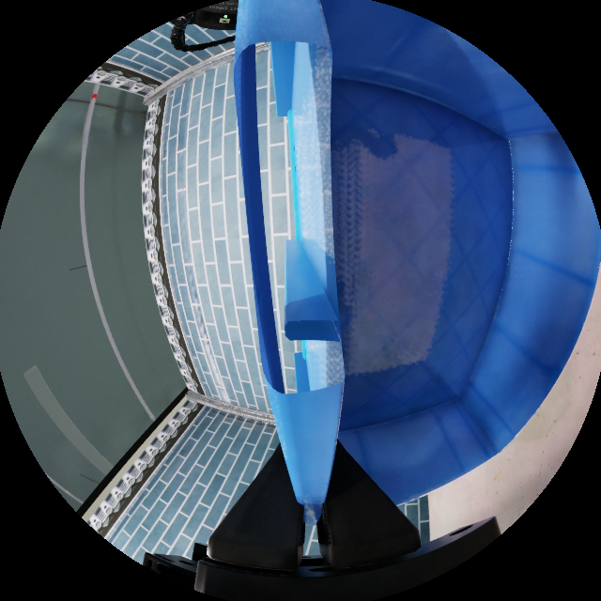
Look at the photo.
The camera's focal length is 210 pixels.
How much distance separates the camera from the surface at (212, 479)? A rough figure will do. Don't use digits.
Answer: Forty-five centimetres
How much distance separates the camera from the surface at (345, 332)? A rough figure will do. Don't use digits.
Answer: Eight centimetres
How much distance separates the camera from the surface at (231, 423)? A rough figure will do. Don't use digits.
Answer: Sixty-seven centimetres
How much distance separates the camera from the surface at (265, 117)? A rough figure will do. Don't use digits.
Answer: Thirty-seven centimetres
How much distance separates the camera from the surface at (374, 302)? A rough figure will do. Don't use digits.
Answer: Eight centimetres
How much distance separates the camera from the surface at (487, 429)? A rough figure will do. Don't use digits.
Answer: Eight centimetres
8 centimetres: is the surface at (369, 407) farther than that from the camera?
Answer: Yes
